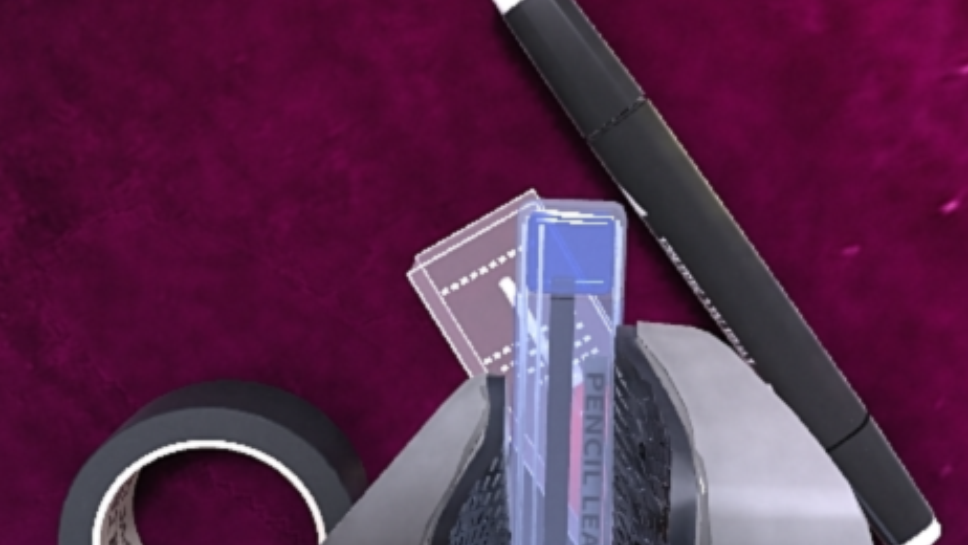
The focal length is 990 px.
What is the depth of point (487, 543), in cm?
12.3
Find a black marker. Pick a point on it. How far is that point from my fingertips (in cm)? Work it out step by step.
Where the fingertips would meet: pixel (564, 382), depth: about 14.2 cm
Black marker: pixel (719, 244), depth: about 19.5 cm
Ahead = object depth - fingertip depth = 19.5 - 14.2 = 5.3 cm
Right of the fingertips: about 2.9 cm
Down from the fingertips: about -1.9 cm
Total distance = sqrt(ahead^2 + right^2 + down^2) = sqrt(5.3^2 + 2.9^2 + (-1.9)^2) = 6.3 cm
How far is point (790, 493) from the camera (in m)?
0.094
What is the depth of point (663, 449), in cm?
10.1
